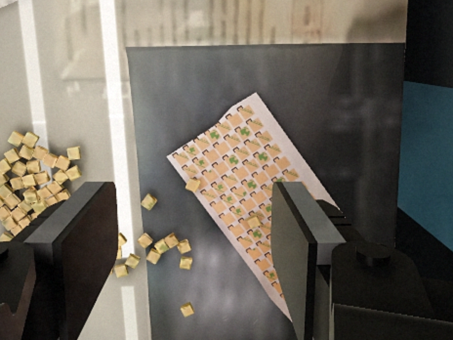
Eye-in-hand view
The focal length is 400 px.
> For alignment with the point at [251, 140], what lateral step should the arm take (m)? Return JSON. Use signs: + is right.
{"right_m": 0.040}
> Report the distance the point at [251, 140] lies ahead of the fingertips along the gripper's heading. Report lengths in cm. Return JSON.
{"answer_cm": 26.2}
